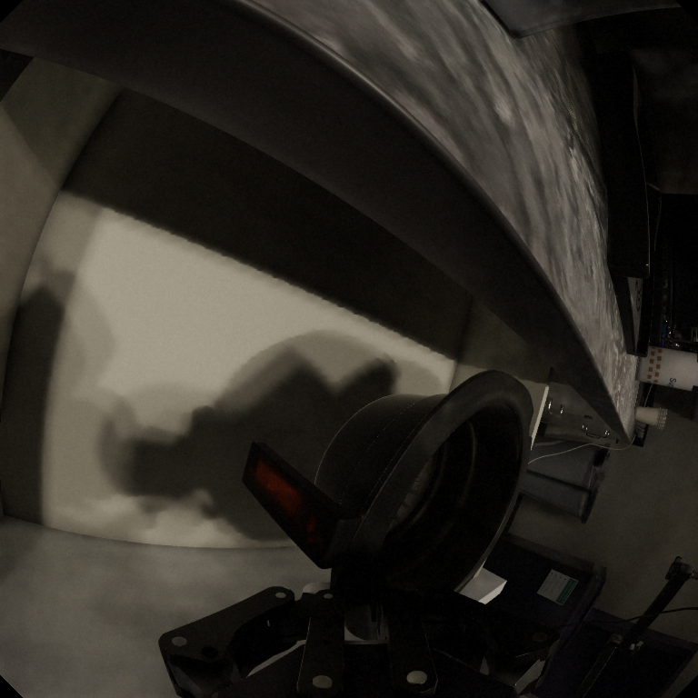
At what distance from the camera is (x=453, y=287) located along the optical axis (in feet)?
1.158

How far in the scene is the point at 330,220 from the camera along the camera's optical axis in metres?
0.249

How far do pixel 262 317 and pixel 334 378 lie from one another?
0.081 metres

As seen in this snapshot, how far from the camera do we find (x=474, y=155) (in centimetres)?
5.7

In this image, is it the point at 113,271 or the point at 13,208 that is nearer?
the point at 13,208

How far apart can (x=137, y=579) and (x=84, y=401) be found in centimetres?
12.2

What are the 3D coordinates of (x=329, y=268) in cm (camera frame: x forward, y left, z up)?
(25.5, 1.5, 6.4)

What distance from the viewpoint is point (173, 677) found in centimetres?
5.7

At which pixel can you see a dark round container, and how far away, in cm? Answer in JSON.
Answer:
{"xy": [449, 460], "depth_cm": 26.4}

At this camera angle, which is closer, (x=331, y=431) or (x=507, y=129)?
(x=507, y=129)

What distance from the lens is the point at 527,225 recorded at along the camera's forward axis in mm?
74

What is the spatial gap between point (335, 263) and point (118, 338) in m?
0.171

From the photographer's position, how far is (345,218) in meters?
0.257

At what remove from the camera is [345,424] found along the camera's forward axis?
0.202 m

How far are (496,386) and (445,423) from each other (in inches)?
1.93

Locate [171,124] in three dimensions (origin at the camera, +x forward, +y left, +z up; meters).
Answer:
(0.162, 0.119, 0.151)

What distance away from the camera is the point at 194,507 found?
0.210m

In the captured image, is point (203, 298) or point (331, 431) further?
point (331, 431)
